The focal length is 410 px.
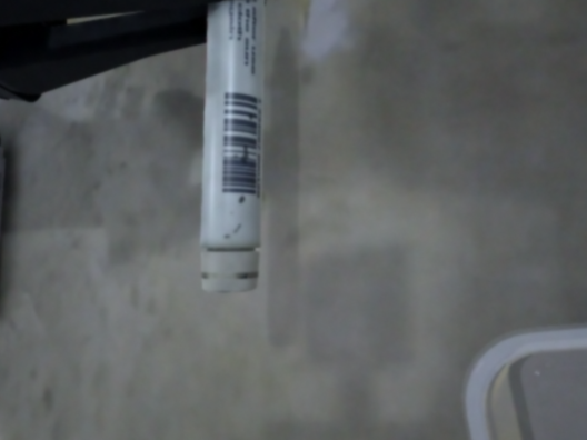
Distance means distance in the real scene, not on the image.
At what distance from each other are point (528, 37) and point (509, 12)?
0.013 m

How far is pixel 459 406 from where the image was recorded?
15.8 centimetres

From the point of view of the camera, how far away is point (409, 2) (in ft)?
0.568

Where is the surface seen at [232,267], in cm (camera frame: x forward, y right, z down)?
(9.5, -1.3, 1.0)

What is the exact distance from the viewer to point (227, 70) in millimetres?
97

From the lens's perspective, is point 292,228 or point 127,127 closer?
point 292,228

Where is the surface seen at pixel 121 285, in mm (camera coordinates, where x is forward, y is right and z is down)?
(234, -92, 34)

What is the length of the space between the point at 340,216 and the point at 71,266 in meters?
0.167

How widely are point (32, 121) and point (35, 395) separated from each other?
0.167 metres

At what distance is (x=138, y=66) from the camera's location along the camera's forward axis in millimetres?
239

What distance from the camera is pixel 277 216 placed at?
0.196 metres

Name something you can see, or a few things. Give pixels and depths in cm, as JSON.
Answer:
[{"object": "white cylinder", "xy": [218, 270], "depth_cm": 9.5}]

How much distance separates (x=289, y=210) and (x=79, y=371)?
0.508ft

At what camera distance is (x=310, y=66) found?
7.57 inches

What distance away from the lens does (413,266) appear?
0.168m

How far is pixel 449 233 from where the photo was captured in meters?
0.162
